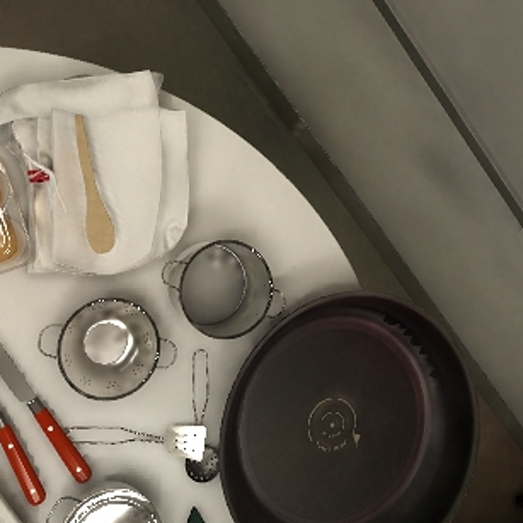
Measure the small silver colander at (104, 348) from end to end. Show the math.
Physical size ~ 9.9 cm
Opposite edges: (66, 381), (148, 313)
Size in the image = sqrt((148 - 66)**2 + (381 - 313)**2) = 107 px
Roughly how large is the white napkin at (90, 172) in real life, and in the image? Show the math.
Physical size ~ 19.2 cm
Opposite edges: (84, 75), (98, 273)
Size in the image = sqrt((98 - 84)**2 + (273 - 75)**2) = 198 px
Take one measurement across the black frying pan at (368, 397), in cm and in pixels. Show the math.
Physical size ~ 29.5 cm
Opposite edges: (225, 407), (478, 407)
Size in the image = 478 - 225 = 253 px
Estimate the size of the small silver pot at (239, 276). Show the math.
Physical size ~ 10.3 cm
Opposite edges: (177, 311), (267, 264)
Size in the image = sqrt((267 - 177)**2 + (311 - 264)**2) = 102 px
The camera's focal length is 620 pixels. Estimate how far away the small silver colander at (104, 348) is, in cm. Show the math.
Depth = focal length * physical size / size in the image = 620 * 9.9 / 107 = 57.4 cm
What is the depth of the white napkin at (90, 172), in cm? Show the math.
Depth = focal length * physical size / size in the image = 620 * 19.2 / 198 = 60.1 cm
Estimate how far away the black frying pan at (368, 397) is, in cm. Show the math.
Depth = focal length * physical size / size in the image = 620 * 29.5 / 253 = 72.3 cm
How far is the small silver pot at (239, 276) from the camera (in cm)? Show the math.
Depth = focal length * physical size / size in the image = 620 * 10.3 / 102 = 62.6 cm
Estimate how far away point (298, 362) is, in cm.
69.8
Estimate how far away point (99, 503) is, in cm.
59.3
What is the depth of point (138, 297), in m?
0.650
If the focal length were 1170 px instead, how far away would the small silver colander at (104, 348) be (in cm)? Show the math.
Depth = focal length * physical size / size in the image = 1170 * 9.9 / 107 = 108.3 cm
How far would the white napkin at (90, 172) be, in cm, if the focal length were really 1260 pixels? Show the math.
Depth = focal length * physical size / size in the image = 1260 * 19.2 / 198 = 122.2 cm
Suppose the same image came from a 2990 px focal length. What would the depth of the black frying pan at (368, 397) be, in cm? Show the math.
Depth = focal length * physical size / size in the image = 2990 * 29.5 / 253 = 348.6 cm
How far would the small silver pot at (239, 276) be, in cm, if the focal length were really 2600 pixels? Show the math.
Depth = focal length * physical size / size in the image = 2600 * 10.3 / 102 = 262.5 cm
